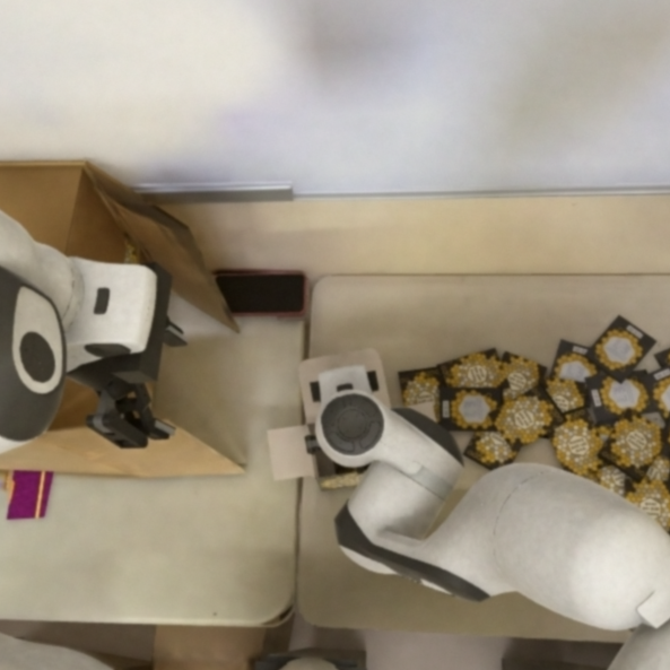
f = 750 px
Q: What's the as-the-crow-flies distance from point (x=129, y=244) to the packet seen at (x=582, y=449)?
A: roughly 0.80 m
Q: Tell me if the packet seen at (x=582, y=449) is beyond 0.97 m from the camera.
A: yes
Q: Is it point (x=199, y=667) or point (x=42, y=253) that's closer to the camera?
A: point (x=42, y=253)
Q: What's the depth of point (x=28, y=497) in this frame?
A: roughly 1.25 m
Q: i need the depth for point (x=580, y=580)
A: roughly 0.54 m
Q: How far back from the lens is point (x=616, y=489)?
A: roughly 1.20 m
